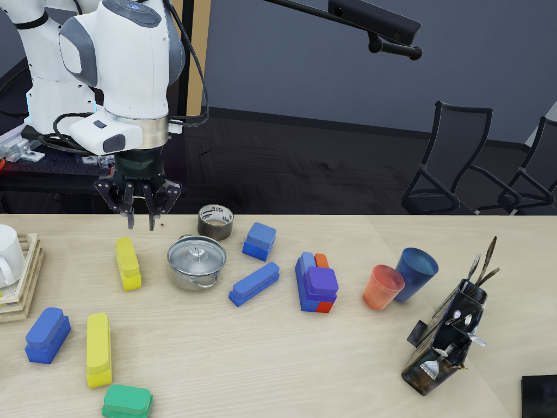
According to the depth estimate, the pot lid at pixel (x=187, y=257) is 67.2 cm from the camera.
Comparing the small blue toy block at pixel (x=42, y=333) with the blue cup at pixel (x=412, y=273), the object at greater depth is the blue cup.
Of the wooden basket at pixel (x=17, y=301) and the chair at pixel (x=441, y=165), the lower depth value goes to the wooden basket.
